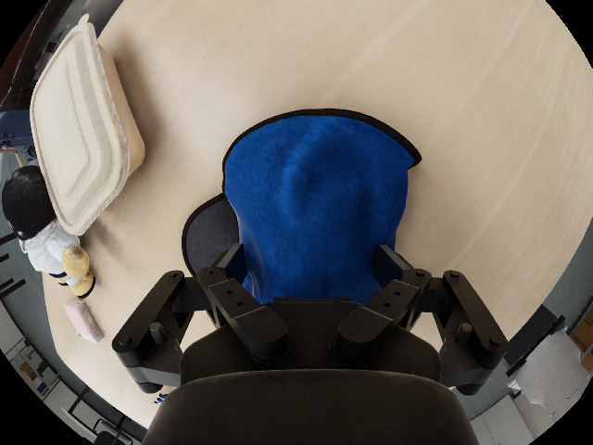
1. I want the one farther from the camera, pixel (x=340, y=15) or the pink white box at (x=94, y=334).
pink white box at (x=94, y=334)
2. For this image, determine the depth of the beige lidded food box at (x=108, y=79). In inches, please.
4.6
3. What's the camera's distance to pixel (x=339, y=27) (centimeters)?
13.0
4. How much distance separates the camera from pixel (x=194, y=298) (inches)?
4.0
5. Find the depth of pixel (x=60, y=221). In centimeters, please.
13.1
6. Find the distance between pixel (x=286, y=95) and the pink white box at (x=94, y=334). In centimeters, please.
41.5
